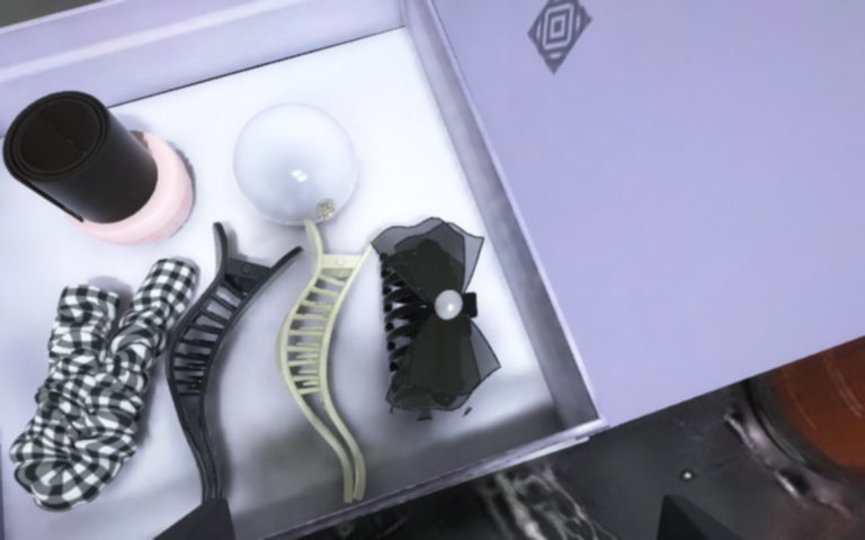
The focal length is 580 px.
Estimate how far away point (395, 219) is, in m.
0.26
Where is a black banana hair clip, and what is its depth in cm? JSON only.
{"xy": [241, 272], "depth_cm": 23.3}
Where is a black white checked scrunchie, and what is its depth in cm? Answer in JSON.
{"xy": [97, 398], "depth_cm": 21.3}
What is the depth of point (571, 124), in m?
0.18
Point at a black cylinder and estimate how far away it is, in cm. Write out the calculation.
Position in the image: (48, 147)
Opposite edges: (43, 197), (120, 121)
Span in pixels = √((120 − 43)² + (197 − 121)²) = 108 px
Real span ≈ 4.2 cm
Distance from the camera = focal length × real span ÷ span in pixels = 580 × 4.2 ÷ 108 = 22.6 cm
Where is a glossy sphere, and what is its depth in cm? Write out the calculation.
Position in the image: (320, 173)
Opposite edges: (233, 163), (357, 163)
Span in pixels = 357 − 233 = 124 px
Real span ≈ 5.0 cm
Distance from the camera = focal length × real span ÷ span in pixels = 580 × 5.0 ÷ 124 = 23.4 cm
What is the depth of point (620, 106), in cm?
16.1
